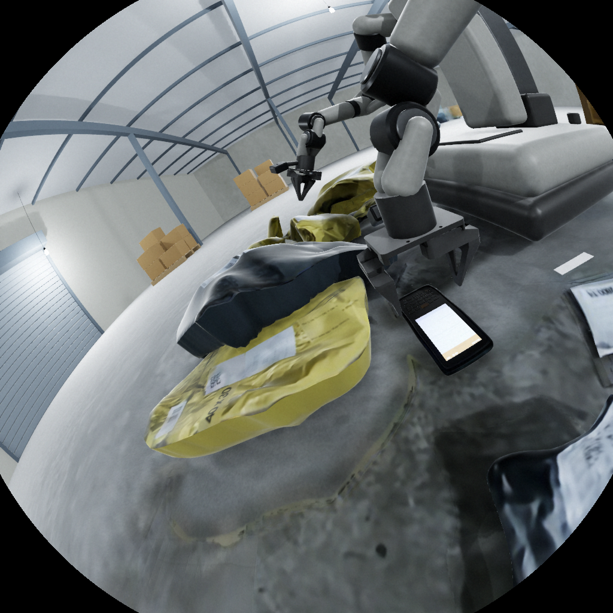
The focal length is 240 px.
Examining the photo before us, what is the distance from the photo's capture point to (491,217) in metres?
0.327

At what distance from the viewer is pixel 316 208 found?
841 millimetres

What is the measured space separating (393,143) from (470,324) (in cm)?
22.4

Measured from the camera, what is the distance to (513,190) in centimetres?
24.4

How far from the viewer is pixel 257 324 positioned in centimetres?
36.3

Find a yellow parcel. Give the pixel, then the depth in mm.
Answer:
(220, 415), 220 mm

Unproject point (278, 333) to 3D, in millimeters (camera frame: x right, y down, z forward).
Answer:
(-41, 39, 352)

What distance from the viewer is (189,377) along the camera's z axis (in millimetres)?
394

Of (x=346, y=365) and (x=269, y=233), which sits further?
(x=269, y=233)

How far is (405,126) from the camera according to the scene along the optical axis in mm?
153

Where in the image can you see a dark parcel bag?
[237,294]

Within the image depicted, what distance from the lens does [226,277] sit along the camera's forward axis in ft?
1.160

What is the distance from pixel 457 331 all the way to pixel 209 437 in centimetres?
31.6

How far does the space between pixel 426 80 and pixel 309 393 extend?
31.8 cm

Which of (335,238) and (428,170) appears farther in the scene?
(335,238)

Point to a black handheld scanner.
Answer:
(465,343)

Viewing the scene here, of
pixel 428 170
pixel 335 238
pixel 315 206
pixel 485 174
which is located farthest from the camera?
pixel 315 206

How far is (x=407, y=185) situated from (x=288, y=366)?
0.730ft

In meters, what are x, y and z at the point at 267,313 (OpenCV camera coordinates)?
(-0.059, 0.010, 0.360)

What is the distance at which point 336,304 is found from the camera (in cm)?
34.1
